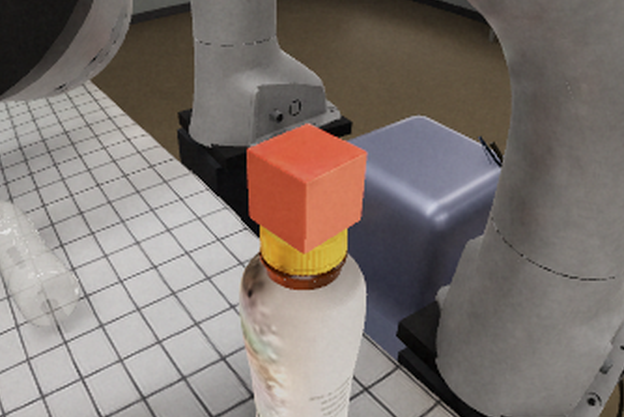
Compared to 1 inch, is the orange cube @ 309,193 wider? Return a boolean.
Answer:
True
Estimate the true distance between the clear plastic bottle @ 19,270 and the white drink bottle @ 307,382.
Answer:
12.5 inches
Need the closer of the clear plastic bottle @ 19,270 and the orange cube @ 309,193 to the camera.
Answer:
The orange cube
